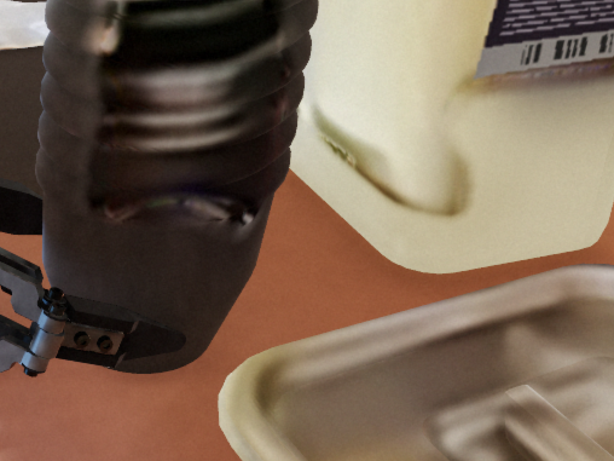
- Can you tell me which is farther away, point <284, 238> or point <75, 321>? Answer in JSON.
- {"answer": "point <284, 238>"}
- Point <264, 42> is how far from the camera, in m? Answer in JSON.
- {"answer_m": 0.448}
- Compute the depth of point <366, 102> in camera coordinates. In m, please. Answer in JSON.
- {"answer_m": 0.620}
- Find the distance between point <102, 91> and the camera. In m, please. Answer in JSON.
- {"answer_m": 0.452}
- Which is closer to the camera if you compare point <383, 21> and point <169, 442>? Answer in JSON.
- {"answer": "point <169, 442>"}
- how far away is point <102, 91> from point <366, 102>
In m, please. Answer in JSON.
- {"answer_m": 0.197}
